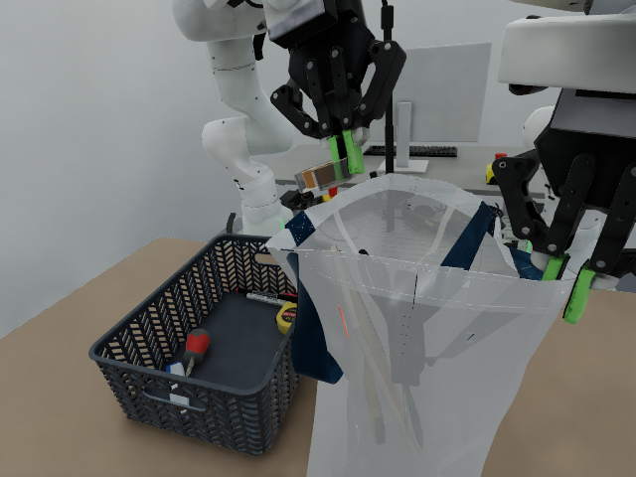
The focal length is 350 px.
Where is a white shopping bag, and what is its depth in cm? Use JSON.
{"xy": [442, 397], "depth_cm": 23.0}
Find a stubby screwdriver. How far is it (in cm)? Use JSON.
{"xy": [193, 349], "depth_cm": 51.7}
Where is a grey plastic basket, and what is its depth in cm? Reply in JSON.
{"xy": [242, 369], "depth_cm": 51.6}
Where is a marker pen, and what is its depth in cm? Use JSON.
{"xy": [267, 294], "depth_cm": 65.0}
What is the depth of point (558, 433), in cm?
39.9
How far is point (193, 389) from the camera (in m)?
0.36
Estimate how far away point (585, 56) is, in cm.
13.0
